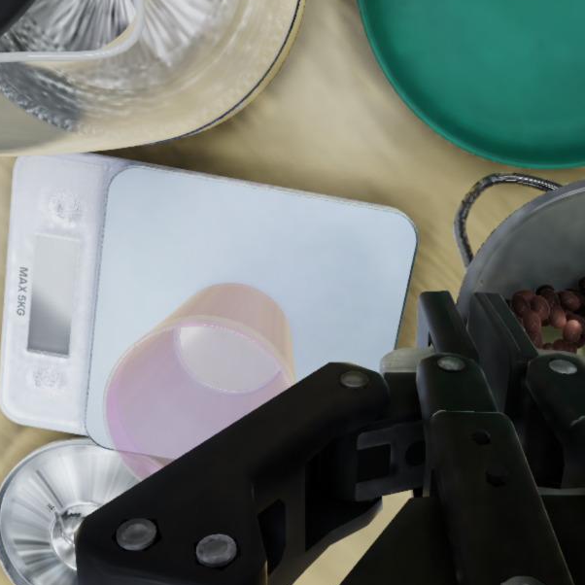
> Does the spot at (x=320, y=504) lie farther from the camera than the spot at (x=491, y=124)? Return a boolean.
false
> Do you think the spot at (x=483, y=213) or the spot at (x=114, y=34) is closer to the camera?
the spot at (x=114, y=34)
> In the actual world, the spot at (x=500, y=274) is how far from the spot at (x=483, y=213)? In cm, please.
15.3 centimeters
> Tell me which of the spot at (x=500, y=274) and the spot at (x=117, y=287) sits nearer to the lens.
the spot at (x=500, y=274)
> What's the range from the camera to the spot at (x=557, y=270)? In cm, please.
21.7 centimeters
